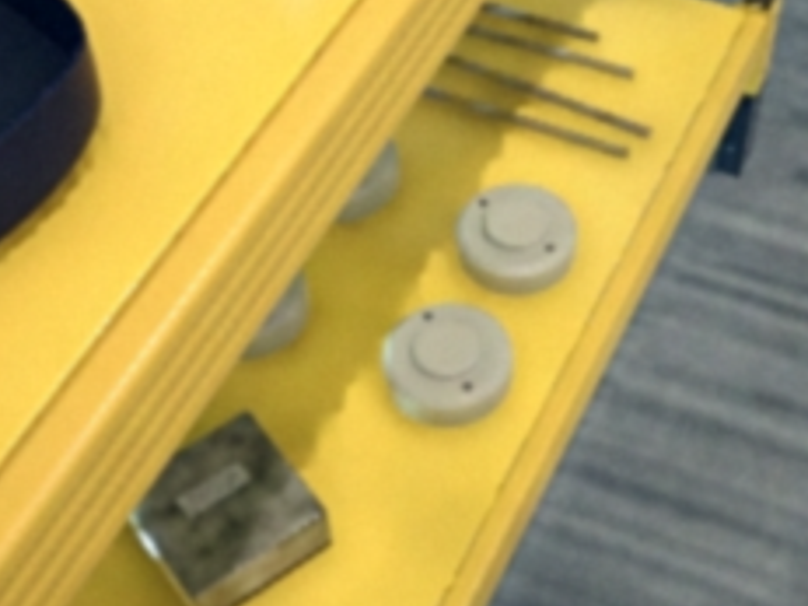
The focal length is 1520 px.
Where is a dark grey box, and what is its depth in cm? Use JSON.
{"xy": [232, 520], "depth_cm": 96.8}
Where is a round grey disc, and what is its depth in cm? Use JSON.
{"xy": [536, 243], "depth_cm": 113.3}
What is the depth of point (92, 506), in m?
0.45
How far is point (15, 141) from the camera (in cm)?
44.8
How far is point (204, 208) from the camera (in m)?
0.48
